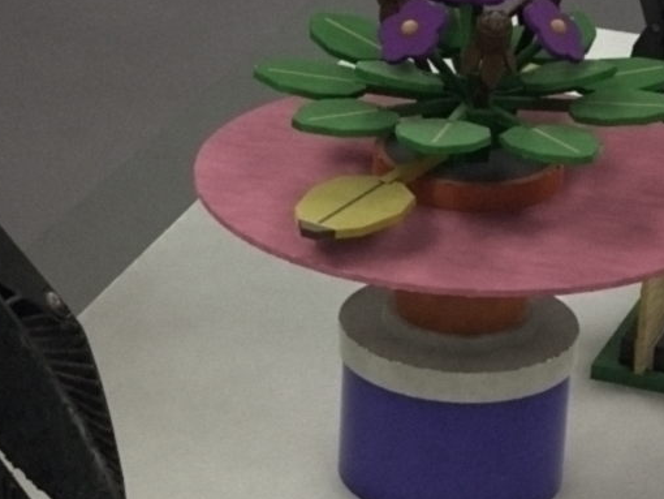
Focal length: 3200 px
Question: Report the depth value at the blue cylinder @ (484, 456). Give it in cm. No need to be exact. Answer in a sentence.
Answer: From where the picture was taken, the blue cylinder @ (484, 456) is about 115 cm away.

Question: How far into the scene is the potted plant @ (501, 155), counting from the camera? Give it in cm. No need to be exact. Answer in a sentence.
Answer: The photo places the potted plant @ (501, 155) at a depth of 114 cm.

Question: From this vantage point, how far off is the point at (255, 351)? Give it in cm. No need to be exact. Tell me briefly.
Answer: The point at (255, 351) is at a depth of 128 cm.

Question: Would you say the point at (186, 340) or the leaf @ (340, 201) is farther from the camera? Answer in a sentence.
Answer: Of the point at (186, 340) and the leaf @ (340, 201), the one farther from the camera is the point at (186, 340).

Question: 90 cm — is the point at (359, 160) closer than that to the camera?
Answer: no

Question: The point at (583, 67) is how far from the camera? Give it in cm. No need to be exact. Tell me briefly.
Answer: The point at (583, 67) sits 112 cm from the camera.

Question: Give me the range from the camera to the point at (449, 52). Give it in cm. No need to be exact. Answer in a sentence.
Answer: The distance between the lens and the point at (449, 52) is 117 cm.

